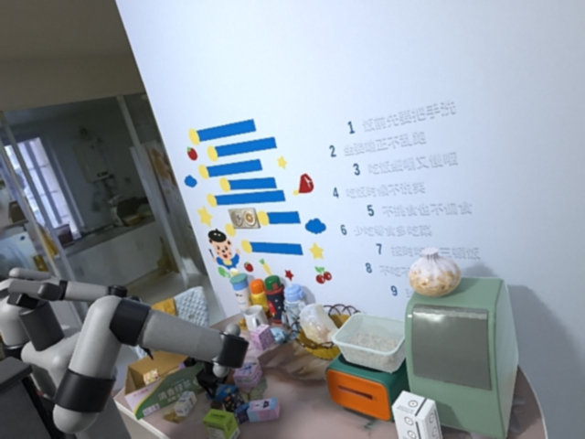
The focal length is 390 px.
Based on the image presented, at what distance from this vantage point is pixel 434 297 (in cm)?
94.1

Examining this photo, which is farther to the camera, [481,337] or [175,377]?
[175,377]

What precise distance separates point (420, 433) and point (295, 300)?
27.92 inches

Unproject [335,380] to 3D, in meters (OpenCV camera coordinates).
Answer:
(0.117, 0.434, 1.045)

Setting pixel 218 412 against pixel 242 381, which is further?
pixel 242 381

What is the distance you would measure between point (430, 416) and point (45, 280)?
44.32 inches

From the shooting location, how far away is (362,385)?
0.992m

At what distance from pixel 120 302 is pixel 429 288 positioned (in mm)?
686

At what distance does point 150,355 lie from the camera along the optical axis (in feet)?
4.255

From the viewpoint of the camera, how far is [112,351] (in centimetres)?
76.5

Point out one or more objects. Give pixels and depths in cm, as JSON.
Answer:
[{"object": "clear food container", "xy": [368, 339], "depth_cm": 99.5}, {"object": "white patterned pack", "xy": [423, 418], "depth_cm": 82.7}, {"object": "yellow basket", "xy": [331, 349], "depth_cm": 125.7}]

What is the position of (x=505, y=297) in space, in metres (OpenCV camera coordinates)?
(0.522, 0.192, 0.948)

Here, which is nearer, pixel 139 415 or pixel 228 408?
pixel 228 408

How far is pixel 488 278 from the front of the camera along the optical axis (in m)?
0.960

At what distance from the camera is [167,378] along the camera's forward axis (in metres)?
1.268

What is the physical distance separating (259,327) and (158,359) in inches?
15.55

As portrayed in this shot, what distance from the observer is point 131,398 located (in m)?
1.237

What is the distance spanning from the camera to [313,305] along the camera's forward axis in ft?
4.597
